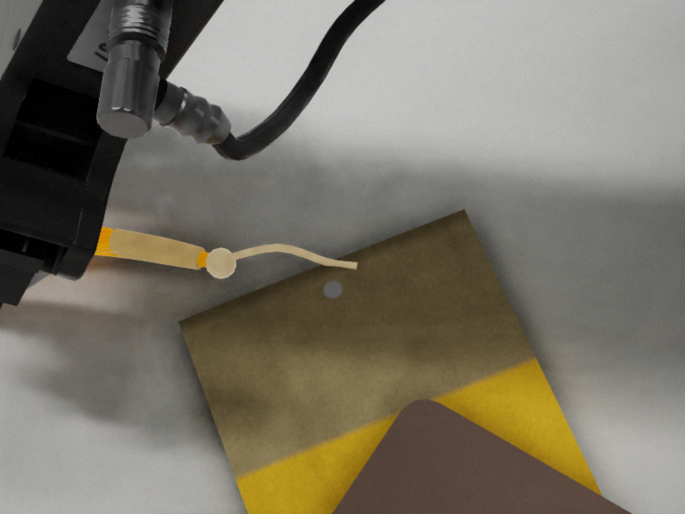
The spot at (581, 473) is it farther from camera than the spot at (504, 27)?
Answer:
No.
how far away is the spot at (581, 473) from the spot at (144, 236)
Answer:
114 millimetres.
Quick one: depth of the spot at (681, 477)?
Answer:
315 millimetres.
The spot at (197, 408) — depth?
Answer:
330 millimetres.
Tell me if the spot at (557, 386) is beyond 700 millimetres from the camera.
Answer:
No.
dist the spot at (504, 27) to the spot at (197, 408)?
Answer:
128 millimetres.
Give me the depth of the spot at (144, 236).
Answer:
339 millimetres.
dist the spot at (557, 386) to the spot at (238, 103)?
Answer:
110 millimetres.
